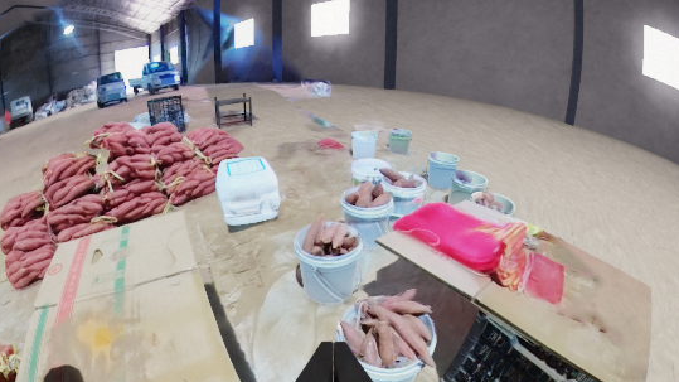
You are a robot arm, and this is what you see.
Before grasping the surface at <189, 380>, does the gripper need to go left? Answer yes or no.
Yes
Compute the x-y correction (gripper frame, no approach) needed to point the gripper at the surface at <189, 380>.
Left: 202 millimeters / down: 250 millimeters
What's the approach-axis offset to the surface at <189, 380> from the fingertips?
Approx. 164 millimeters
